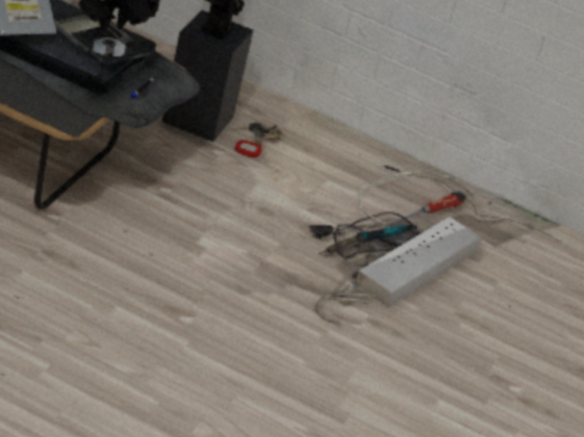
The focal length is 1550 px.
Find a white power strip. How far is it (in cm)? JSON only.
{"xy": [432, 250], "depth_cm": 365.2}
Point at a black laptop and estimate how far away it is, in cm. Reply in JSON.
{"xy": [36, 48], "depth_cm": 343.2}
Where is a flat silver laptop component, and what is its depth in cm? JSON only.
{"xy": [17, 12], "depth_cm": 339.4}
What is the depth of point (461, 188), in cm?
395.6
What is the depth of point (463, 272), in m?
3.69
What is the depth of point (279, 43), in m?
4.02
